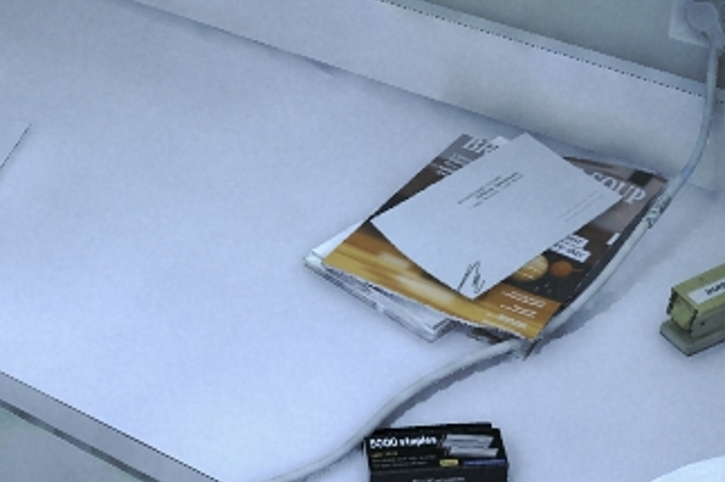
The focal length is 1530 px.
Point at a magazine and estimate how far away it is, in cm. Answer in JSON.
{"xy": [535, 290], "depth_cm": 136.9}
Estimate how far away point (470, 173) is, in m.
1.50
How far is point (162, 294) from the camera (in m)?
1.43
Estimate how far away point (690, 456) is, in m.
1.24
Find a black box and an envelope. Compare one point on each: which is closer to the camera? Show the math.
Black box: at (396, 462), depth ≈ 120.5 cm
Envelope: at (519, 207), depth ≈ 145.8 cm
Depths: 120.5 < 145.8
Closer to the camera: black box
